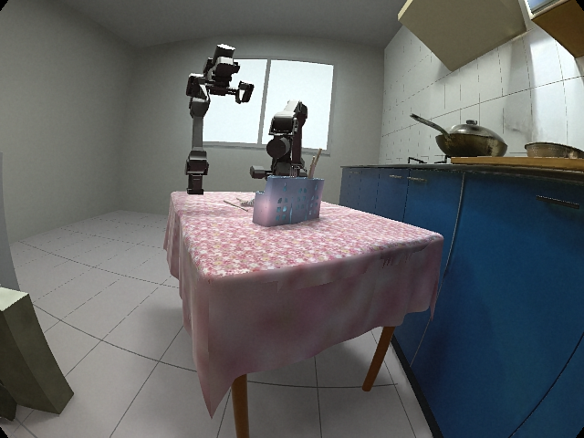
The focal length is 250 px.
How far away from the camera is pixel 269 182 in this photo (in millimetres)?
506

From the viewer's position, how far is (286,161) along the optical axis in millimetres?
758

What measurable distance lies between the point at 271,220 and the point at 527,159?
0.557 m

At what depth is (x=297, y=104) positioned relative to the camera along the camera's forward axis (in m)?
0.812

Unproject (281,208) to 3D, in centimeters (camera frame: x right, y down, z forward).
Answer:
(-2.3, -2.3, 53.8)

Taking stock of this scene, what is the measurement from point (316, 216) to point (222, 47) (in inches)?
21.86

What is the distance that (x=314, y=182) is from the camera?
0.608m

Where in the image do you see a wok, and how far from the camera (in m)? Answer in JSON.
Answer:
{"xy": [462, 139], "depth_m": 0.749}

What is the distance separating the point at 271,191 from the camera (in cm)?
50.6

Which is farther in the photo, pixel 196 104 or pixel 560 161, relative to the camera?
pixel 196 104

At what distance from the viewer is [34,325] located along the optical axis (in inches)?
13.84

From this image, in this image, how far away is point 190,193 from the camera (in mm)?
883

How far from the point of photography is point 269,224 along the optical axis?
52.3cm

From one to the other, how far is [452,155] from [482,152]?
0.148 meters

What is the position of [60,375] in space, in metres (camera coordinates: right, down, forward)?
(-0.708, 0.479, 0.402)

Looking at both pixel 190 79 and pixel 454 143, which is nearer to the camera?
pixel 190 79

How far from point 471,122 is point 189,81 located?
1.072 metres

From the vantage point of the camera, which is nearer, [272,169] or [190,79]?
[190,79]

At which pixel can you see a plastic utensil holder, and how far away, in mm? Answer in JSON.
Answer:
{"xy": [305, 198], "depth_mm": 600}

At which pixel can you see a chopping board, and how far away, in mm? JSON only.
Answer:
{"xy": [540, 163], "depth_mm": 280}
